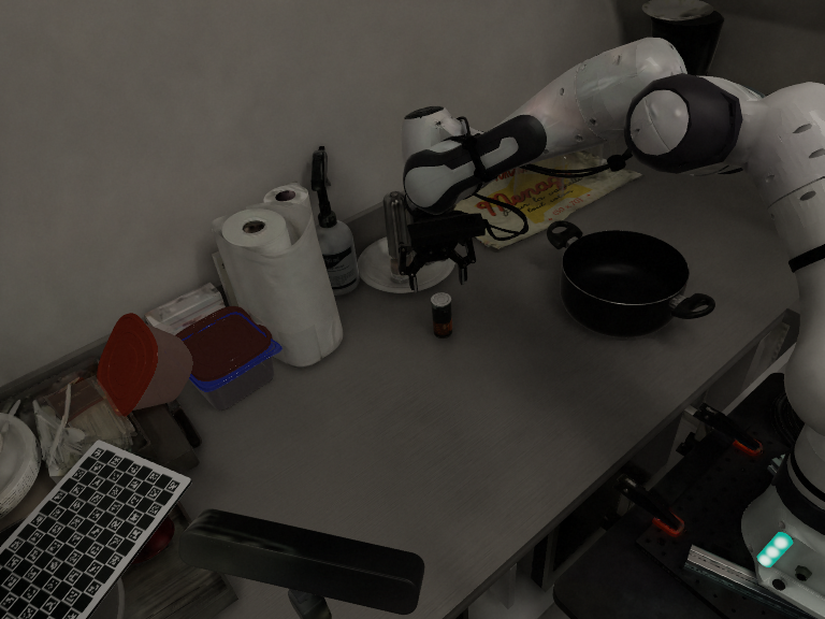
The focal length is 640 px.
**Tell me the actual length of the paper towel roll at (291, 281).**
1.1 feet.

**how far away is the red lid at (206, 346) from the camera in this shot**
4.0 feet.

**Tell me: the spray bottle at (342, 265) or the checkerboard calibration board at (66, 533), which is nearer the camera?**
The checkerboard calibration board.

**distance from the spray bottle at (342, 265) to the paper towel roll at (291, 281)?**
0.9 feet.

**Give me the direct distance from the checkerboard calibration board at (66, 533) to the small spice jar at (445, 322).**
2.4 feet.

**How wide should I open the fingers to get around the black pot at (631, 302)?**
0.9 feet.

